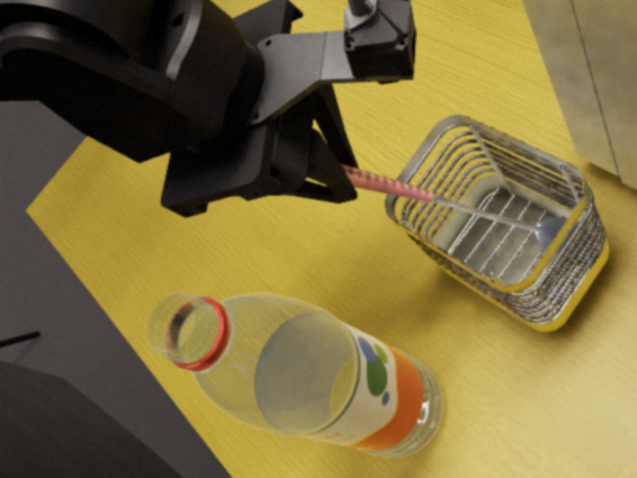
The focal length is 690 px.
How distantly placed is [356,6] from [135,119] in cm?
9.9

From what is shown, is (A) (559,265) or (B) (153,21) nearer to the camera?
(B) (153,21)

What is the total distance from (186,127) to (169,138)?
0.01m

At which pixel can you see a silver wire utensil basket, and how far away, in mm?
(485, 250), 466 mm

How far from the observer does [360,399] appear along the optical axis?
0.35 metres

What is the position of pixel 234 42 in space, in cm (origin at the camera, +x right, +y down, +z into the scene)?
(-3.5, -8.2, 28.9)

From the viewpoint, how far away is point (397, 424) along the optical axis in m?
0.39

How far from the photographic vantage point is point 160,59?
0.911 feet

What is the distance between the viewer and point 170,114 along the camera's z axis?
10.82 inches

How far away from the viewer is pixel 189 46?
0.27m

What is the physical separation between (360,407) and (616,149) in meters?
0.21

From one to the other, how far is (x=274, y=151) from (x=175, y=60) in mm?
57

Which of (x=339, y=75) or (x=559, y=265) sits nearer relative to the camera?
(x=339, y=75)

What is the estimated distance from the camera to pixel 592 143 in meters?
0.40

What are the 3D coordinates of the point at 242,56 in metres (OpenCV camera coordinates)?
(-0.032, -0.077, 0.292)

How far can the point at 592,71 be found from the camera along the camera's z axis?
1.071 feet

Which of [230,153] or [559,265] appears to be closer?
[230,153]

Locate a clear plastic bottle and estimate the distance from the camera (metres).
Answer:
(394,403), 0.379 metres

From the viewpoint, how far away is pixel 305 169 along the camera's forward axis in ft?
1.04
